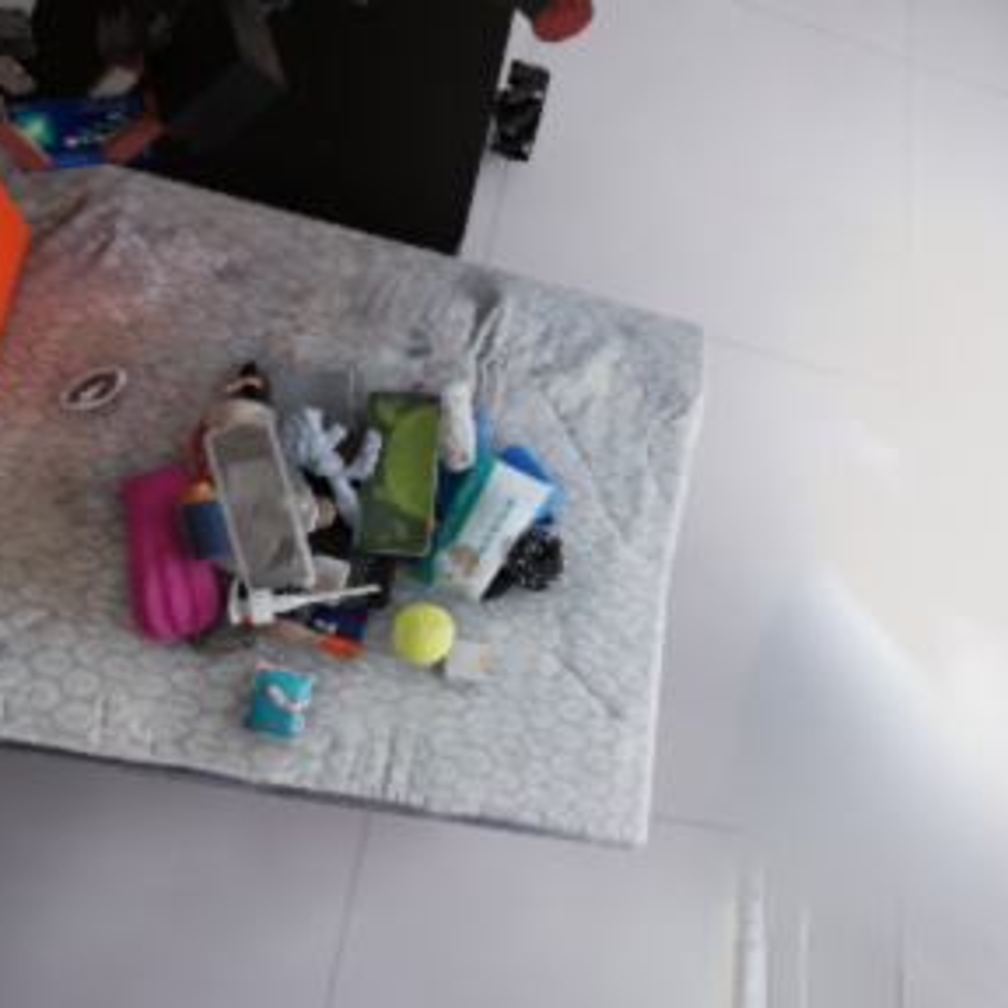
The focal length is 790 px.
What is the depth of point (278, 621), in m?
0.698
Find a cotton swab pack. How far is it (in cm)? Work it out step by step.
Position in the image: (456, 565)
Edge pixels: (452, 591), (513, 469)
Apparent span = sqrt((513 - 452)**2 + (591 - 469)**2) = 136 px
Actual span ~ 12.9 cm
Depth = focal length * actual span / apparent span = 790 * 12.9 / 136 = 74.9 cm
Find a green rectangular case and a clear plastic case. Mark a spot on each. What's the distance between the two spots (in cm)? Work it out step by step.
Green rectangular case: pixel (404, 449), depth ~ 73.5 cm
Clear plastic case: pixel (264, 509), depth ~ 69.7 cm
Difference across the image ~ 12.9 cm
Depth difference = 73.5 - 69.7 = 3.8 cm
Straight-line distance = sqrt(difference across the image**2 + depth difference**2) = sqrt(12.9**2 + 3.8**2) = 13.4 cm
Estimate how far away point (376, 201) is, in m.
0.971
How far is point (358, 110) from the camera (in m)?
1.001
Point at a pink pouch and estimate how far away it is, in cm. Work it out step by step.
Position in the image: (190, 607)
Edge pixels: (163, 469), (176, 636)
Apparent span = sqrt((176 - 163)**2 + (636 - 469)**2) = 168 px
Actual span ~ 15.0 cm
Depth = focal length * actual span / apparent span = 790 * 15.0 / 168 = 70.5 cm
